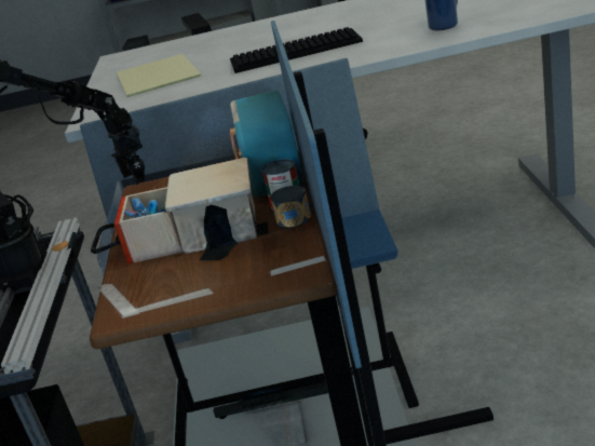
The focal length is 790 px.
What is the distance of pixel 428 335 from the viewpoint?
7.057 ft

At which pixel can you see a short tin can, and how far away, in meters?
(295,212), 1.407 meters

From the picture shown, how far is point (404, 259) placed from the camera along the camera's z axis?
8.265ft

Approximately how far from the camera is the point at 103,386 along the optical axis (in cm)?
224.2

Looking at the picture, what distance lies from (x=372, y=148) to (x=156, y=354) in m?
1.45

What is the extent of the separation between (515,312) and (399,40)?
80.0cm

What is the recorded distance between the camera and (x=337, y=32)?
2233 millimetres

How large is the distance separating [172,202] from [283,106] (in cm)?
32.5

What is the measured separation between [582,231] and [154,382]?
135.5 centimetres

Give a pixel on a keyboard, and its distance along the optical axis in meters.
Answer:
[309,46], 2.159 meters

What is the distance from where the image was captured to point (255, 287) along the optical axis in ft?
4.15

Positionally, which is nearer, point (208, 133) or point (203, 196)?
point (203, 196)

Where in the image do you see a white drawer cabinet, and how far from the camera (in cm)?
(211, 208), 137.7 cm

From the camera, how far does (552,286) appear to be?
2.23 meters

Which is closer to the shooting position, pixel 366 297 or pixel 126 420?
pixel 126 420

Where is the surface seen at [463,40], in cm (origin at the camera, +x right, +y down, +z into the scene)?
(41.7, -45.8, 199.8)

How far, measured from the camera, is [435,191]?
2891 millimetres

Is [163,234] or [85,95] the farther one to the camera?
[85,95]

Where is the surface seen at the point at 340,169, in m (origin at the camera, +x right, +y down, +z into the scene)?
(0.099, -0.123, 1.815)

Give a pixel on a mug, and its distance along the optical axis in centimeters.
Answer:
(446, 1), 207.4 centimeters

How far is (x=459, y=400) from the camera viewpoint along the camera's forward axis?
1.90 metres
